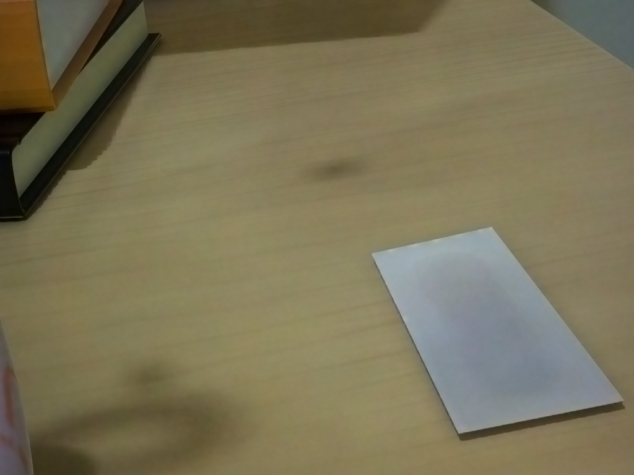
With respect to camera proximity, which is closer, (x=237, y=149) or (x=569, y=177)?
(x=569, y=177)

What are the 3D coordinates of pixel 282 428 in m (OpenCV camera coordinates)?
(-0.008, 0.042, 0.297)

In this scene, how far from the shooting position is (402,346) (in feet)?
1.067

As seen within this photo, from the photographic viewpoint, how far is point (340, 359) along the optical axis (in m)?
0.323

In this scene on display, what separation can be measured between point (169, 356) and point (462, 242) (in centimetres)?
8.9

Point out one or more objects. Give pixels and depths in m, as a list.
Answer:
- white rectangular strip (529, 370): 0.303 m

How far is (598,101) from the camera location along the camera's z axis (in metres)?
0.471

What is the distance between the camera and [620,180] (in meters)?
0.405

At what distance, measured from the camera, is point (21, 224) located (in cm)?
42.0

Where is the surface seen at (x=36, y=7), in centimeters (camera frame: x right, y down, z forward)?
(-8.7, -7.2, 42.4)

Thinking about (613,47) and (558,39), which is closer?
(558,39)

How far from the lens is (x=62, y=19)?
0.478 m

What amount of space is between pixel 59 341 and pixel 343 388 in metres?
0.080

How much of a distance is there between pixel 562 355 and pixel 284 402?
6.4 centimetres

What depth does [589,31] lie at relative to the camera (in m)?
1.069

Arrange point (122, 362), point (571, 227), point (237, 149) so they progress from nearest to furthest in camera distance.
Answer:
1. point (122, 362)
2. point (571, 227)
3. point (237, 149)

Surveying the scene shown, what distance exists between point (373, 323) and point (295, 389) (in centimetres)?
3.5

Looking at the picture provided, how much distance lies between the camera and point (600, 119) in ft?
1.492
